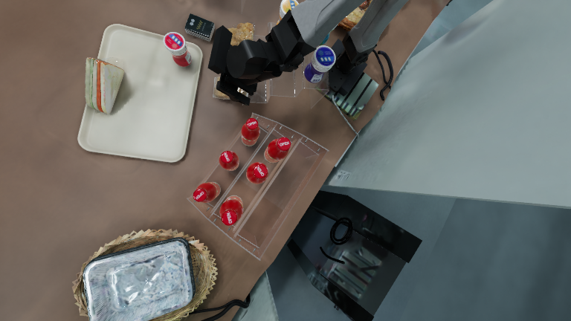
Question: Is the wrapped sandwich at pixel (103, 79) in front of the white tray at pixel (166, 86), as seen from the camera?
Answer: yes

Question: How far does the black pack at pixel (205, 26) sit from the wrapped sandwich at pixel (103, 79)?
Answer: Best guess: 12.7 inches.

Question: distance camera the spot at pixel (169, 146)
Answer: About 22.5 inches from the camera.

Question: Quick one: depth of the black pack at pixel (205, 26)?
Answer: 23.8 inches.

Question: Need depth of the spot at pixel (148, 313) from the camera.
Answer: Around 18.0 inches.

